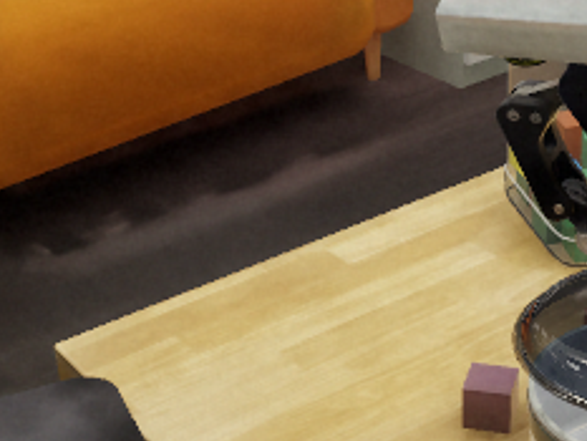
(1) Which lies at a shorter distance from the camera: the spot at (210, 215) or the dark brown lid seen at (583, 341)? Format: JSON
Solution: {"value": "dark brown lid seen at (583, 341)"}
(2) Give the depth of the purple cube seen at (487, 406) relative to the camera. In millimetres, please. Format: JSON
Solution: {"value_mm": 737}
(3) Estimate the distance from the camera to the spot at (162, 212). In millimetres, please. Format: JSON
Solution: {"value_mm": 2569}
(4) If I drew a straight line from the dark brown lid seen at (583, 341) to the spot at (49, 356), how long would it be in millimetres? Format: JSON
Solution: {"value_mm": 1631}
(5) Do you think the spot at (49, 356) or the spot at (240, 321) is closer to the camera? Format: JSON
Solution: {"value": "spot at (240, 321)"}
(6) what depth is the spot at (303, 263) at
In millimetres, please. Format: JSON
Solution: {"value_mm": 913}
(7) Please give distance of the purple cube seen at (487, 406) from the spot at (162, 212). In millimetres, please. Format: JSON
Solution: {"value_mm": 1867}
